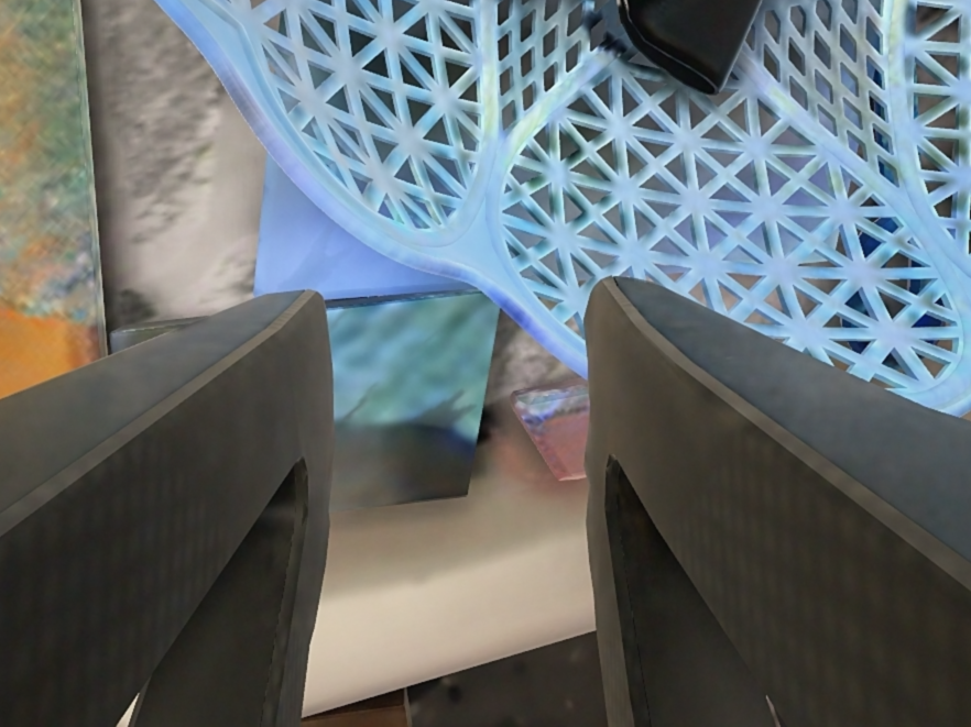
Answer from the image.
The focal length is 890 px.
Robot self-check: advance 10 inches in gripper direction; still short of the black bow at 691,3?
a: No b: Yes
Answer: a: No
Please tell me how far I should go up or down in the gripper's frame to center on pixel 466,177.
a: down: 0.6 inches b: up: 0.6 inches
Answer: a: down: 0.6 inches
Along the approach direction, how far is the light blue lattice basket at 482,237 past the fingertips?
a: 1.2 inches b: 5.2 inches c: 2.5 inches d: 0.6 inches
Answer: c: 2.5 inches
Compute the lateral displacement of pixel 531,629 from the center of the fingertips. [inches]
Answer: right: 0.7 inches
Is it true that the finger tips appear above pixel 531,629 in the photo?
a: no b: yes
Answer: b: yes
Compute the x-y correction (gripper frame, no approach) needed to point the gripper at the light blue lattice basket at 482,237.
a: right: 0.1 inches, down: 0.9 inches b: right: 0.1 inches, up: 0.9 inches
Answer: a: right: 0.1 inches, down: 0.9 inches
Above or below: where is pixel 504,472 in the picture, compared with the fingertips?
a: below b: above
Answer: a: below
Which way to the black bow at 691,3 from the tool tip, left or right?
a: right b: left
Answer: a: right
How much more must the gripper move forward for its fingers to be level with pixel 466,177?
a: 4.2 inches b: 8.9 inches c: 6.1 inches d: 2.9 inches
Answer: d: 2.9 inches
